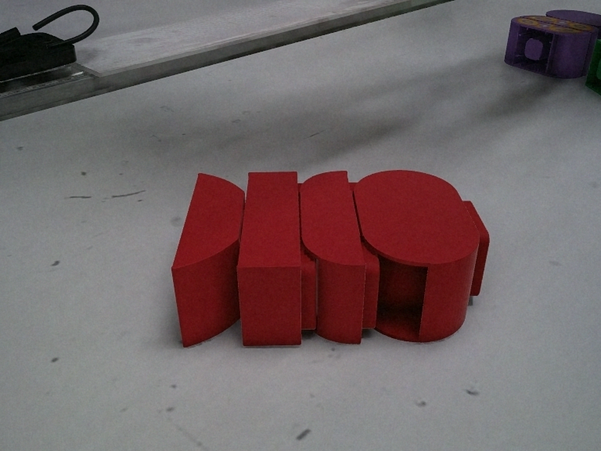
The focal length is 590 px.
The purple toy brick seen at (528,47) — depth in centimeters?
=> 43.9
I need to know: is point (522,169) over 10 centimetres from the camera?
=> Yes
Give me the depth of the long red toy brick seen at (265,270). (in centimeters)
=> 17.6
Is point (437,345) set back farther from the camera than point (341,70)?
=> No
